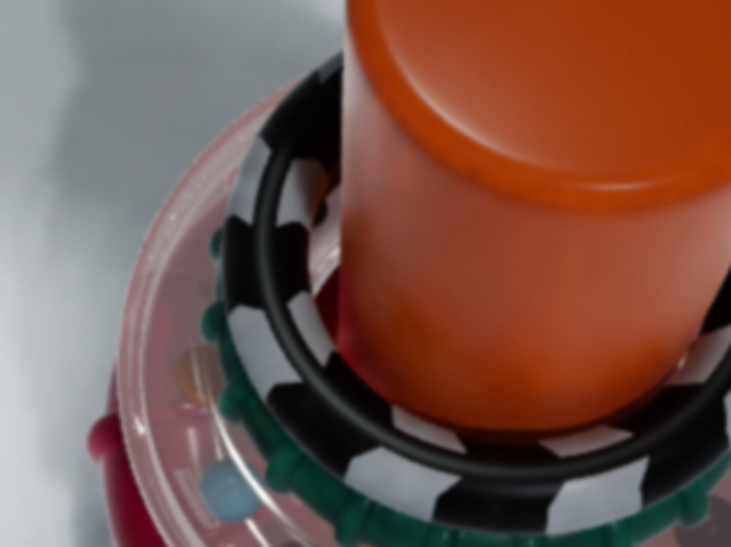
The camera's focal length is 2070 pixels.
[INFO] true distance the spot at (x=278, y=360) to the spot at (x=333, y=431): 0.9 centimeters
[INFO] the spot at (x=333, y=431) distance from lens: 20.5 centimeters
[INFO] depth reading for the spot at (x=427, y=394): 21.0 centimeters
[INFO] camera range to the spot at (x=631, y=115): 16.6 centimeters
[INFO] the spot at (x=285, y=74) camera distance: 38.9 centimeters
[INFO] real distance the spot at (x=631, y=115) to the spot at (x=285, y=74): 22.7 centimeters
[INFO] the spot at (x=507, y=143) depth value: 16.4 centimeters
